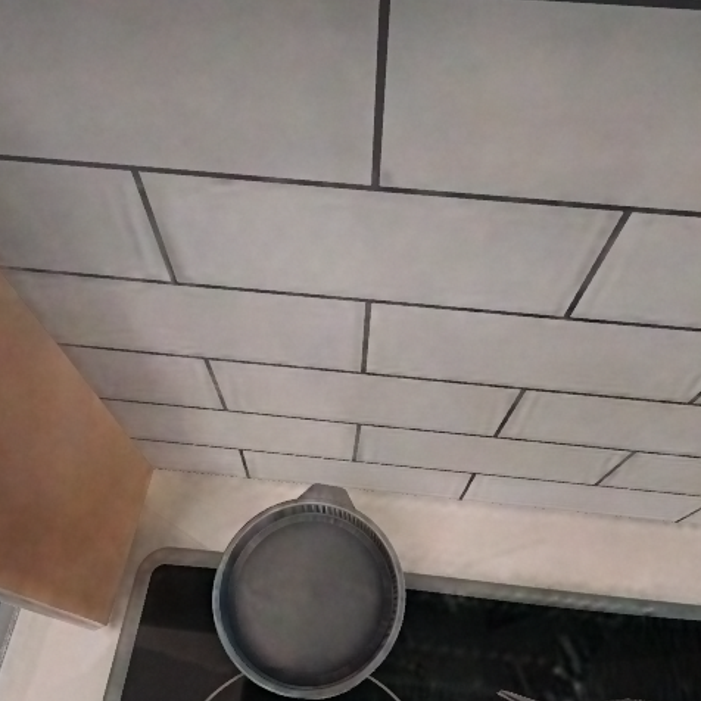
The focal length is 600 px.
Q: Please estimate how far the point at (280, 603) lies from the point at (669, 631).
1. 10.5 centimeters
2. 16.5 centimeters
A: 2
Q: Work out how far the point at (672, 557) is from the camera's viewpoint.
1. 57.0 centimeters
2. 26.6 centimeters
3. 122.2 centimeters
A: 2
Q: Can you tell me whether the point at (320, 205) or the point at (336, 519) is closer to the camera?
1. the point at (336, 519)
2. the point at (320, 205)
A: 2
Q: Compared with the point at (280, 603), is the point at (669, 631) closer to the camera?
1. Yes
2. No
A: 2
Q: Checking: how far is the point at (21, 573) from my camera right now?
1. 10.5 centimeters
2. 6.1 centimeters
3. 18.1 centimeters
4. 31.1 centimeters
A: 3
